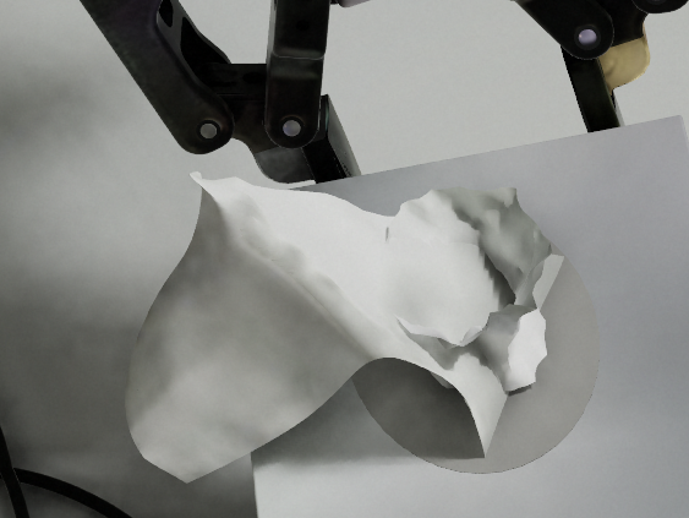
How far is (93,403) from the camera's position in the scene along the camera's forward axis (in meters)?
0.806

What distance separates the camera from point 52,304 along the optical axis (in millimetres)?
833

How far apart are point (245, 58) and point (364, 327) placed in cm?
31.3

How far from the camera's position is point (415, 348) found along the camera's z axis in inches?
23.34

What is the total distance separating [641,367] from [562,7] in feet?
0.288

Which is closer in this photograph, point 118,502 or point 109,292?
point 118,502

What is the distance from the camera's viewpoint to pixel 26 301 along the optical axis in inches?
32.90

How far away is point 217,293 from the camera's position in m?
0.603

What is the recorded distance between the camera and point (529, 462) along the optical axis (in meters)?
0.605

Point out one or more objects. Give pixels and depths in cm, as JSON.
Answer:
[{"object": "tissue", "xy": [284, 316], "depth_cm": 59.5}]

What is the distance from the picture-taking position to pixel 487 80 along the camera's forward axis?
2.819 feet

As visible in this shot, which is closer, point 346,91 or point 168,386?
point 168,386

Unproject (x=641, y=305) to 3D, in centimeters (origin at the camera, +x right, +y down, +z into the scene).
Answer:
(6.5, 1.0, 62.7)

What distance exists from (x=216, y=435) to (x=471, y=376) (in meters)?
0.057

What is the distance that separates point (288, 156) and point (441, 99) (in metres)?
0.187

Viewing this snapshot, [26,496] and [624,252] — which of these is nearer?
[624,252]

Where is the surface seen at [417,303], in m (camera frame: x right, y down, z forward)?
(0.015, 0.009, 0.605)

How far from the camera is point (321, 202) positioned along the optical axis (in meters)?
0.610
